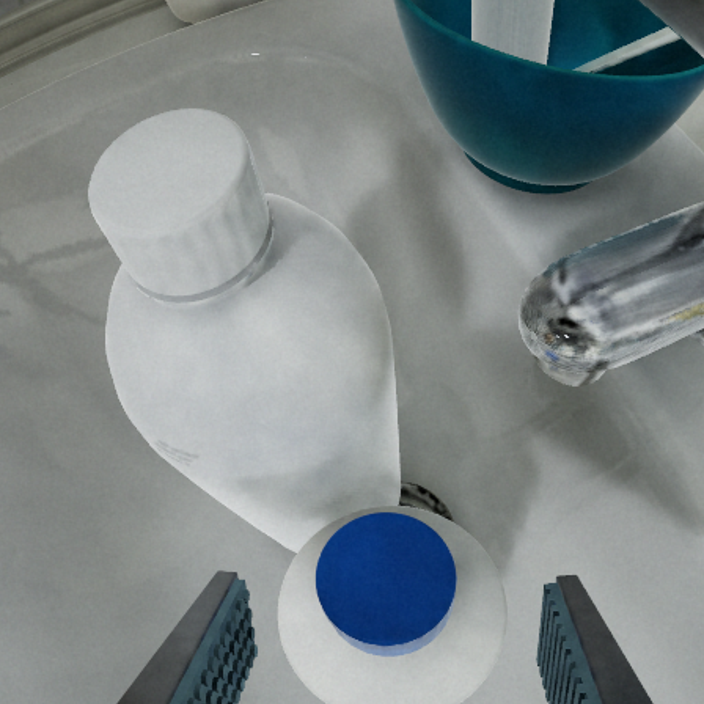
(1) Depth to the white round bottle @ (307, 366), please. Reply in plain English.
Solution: Along the camera's viewing axis, the white round bottle @ (307, 366) is 13.7 cm out.
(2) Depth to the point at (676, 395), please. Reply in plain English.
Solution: Along the camera's viewing axis, the point at (676, 395) is 19.2 cm out.
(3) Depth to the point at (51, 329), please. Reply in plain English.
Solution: Along the camera's viewing axis, the point at (51, 329) is 33.3 cm out.
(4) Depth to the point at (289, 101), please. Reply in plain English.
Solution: Along the camera's viewing axis, the point at (289, 101) is 31.7 cm out.
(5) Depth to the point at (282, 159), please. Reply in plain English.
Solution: Along the camera's viewing axis, the point at (282, 159) is 34.0 cm out.
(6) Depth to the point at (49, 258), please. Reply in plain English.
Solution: Along the camera's viewing axis, the point at (49, 258) is 32.6 cm out.
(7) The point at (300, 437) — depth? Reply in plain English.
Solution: Looking through the camera, the point at (300, 437) is about 14.6 cm away.
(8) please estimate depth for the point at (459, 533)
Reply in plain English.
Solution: Measured from the camera, the point at (459, 533) is 18.5 cm away.
